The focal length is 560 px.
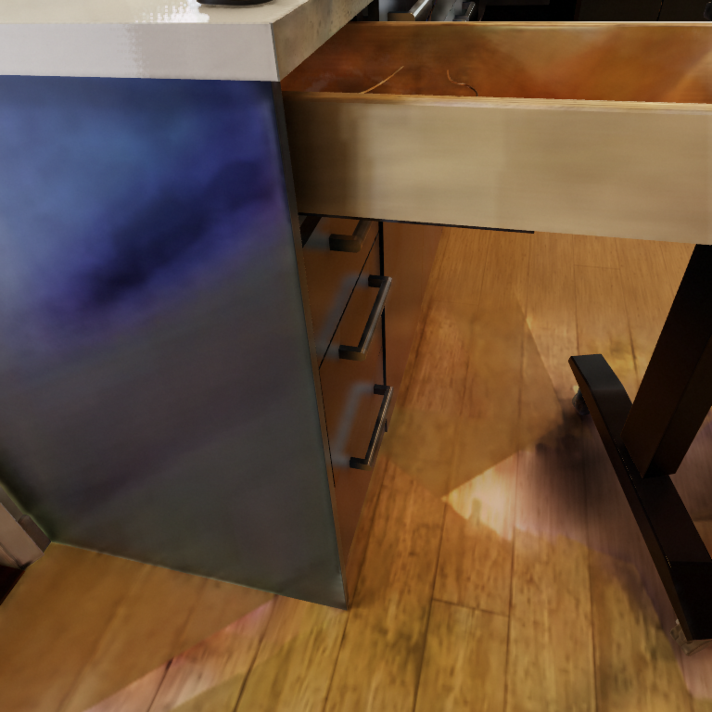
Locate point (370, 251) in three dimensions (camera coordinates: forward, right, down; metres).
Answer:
(0.808, 0.021, -0.151)

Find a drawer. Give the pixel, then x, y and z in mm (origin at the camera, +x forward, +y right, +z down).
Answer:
(344, 382), at (751, -16, 36)

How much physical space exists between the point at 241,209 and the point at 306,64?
0.302 m

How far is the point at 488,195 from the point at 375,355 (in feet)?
1.652

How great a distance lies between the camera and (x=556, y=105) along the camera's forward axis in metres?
0.407

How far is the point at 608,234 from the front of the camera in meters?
0.461

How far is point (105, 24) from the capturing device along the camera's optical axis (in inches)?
15.05

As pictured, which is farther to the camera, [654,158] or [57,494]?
[57,494]

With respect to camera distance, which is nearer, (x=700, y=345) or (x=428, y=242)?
(x=700, y=345)

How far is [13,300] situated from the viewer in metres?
0.640

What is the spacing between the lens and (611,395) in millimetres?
1116

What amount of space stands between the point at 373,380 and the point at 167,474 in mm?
362

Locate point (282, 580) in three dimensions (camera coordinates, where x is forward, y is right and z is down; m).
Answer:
(0.968, -0.128, 0.391)

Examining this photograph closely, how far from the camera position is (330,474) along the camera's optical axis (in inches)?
28.95

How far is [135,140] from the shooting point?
18.20 inches

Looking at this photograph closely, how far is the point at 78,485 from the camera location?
0.916 m

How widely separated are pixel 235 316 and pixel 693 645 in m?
0.882

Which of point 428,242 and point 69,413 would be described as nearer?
point 69,413
